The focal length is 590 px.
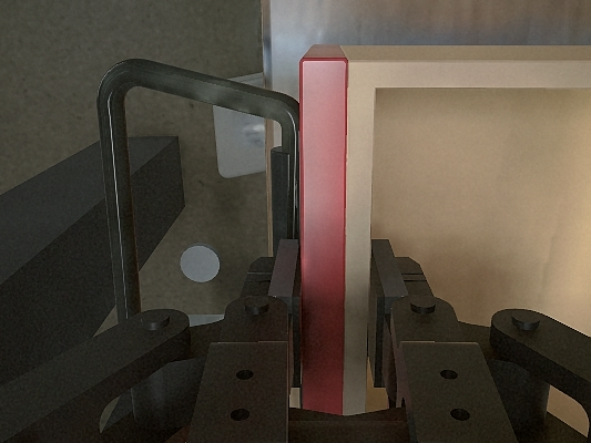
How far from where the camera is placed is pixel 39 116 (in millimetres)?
1121

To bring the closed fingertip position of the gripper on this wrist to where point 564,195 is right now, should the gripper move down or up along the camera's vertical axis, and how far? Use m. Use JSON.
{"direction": "up", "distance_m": 0.025}

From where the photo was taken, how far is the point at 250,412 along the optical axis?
0.076 m

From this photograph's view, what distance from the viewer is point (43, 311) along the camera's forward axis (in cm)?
57.3

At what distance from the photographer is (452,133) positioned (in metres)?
0.201

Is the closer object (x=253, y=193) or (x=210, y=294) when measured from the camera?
(x=253, y=193)

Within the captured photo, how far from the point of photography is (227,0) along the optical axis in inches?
40.98

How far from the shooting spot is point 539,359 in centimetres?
9.7

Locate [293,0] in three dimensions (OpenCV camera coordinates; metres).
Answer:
(-0.001, -0.084, 0.223)

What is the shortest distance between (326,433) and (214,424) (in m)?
0.016

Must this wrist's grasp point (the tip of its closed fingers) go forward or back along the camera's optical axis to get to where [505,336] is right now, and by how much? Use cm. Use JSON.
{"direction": "back", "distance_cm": 4.9}

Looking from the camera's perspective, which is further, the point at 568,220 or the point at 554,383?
the point at 568,220

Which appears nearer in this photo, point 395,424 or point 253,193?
point 395,424

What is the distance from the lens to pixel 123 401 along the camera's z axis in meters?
1.170

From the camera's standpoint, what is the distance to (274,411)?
0.250 ft

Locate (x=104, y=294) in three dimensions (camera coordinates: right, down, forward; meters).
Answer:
(-0.234, 0.089, 0.731)

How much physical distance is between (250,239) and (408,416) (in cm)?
111.2

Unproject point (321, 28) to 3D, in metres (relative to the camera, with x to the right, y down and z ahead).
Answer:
(0.010, -0.074, 0.226)

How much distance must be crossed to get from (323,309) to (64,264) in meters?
0.551

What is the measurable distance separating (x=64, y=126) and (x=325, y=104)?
1113 millimetres

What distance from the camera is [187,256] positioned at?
83.7 cm

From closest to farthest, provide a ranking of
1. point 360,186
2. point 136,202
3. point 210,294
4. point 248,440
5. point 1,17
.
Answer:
point 248,440 < point 360,186 < point 136,202 < point 1,17 < point 210,294

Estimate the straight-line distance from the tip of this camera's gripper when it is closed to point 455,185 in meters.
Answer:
0.077

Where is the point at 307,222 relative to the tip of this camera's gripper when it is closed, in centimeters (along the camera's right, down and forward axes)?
(-0.8, -1.6, -3.0)

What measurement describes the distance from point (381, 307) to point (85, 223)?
61.3 centimetres

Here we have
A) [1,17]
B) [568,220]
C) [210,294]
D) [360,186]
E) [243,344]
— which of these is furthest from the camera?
[210,294]

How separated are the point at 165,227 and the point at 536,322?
0.953m
